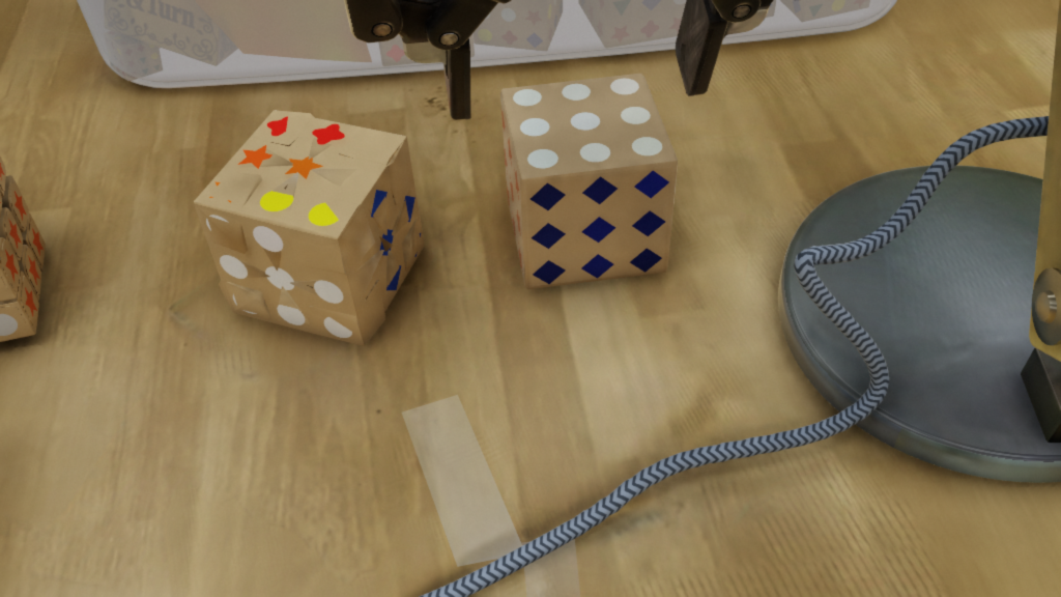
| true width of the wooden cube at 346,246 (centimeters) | 9 |
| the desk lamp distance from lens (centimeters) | 37 |
